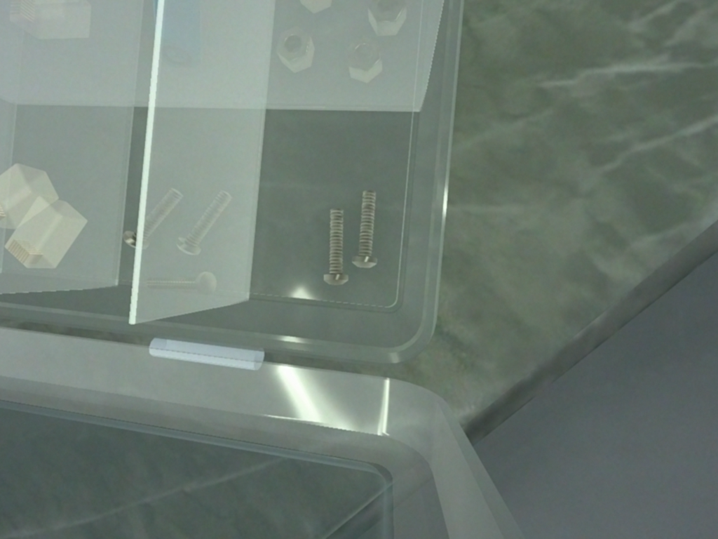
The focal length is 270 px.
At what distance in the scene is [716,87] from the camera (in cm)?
7.5

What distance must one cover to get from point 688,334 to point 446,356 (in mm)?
87

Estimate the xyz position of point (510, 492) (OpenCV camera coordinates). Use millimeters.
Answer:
(51, 76, 92)

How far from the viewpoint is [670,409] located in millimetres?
78

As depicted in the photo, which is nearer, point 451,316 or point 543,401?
point 451,316

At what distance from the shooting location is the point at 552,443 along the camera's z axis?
9.6 centimetres

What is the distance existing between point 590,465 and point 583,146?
94mm

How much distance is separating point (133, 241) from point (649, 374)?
174mm

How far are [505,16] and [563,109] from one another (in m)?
0.033

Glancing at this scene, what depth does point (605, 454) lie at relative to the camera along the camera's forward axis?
8.1 centimetres

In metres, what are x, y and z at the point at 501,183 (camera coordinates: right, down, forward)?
(0.043, -0.026, 0.082)

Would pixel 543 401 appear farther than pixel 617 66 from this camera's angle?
Yes

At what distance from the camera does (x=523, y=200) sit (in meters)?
0.081

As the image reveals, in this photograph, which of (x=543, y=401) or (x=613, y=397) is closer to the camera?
(x=613, y=397)

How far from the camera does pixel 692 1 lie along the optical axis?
0.076 metres

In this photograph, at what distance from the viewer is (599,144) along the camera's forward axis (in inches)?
3.09

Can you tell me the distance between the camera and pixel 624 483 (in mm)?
72
